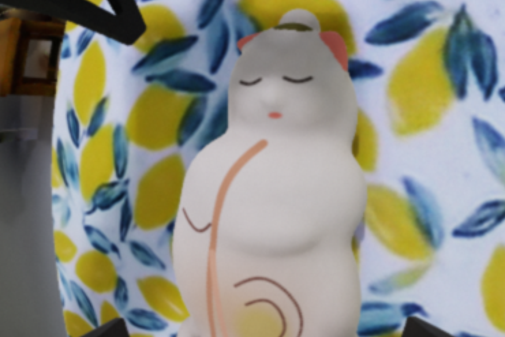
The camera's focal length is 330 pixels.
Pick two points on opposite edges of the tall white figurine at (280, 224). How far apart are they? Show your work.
True size ≈ 7.9 cm
Edge pixels: (176, 221), (355, 227)
Size in the image = √((355 − 176)² + (227 − 221)²) = 179 px
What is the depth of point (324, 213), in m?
0.12
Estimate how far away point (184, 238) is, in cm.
14.2
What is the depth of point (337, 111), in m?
0.13
